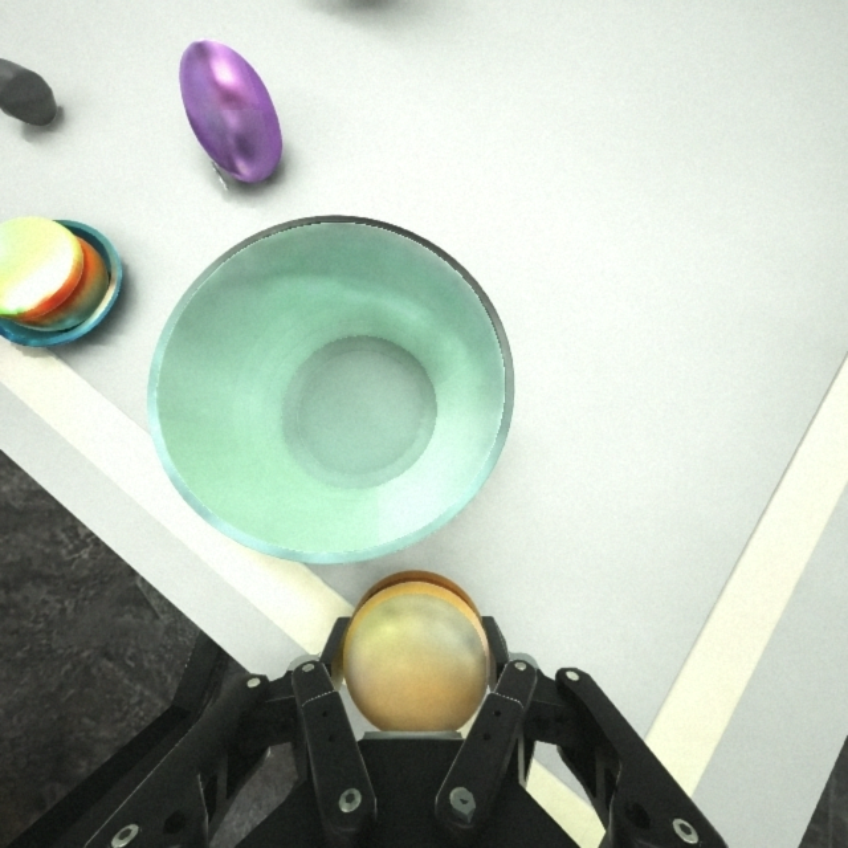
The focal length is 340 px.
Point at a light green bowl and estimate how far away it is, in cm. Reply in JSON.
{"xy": [384, 402], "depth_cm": 23.1}
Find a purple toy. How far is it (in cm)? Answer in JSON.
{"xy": [239, 135], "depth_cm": 22.8}
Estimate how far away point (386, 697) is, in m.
0.142
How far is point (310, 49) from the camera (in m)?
0.295
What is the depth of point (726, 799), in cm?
18.7
